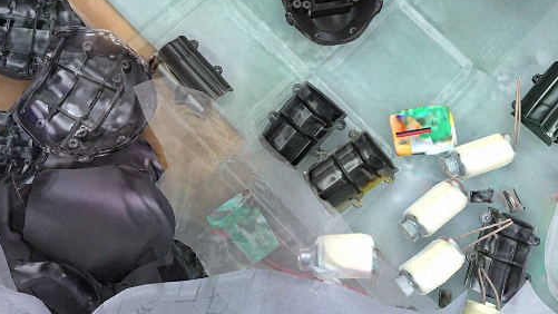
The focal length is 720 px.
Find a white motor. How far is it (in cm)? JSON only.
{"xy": [437, 209], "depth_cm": 33.0}
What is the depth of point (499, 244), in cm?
34.4
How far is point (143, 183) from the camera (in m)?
0.297
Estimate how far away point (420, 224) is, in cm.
33.1
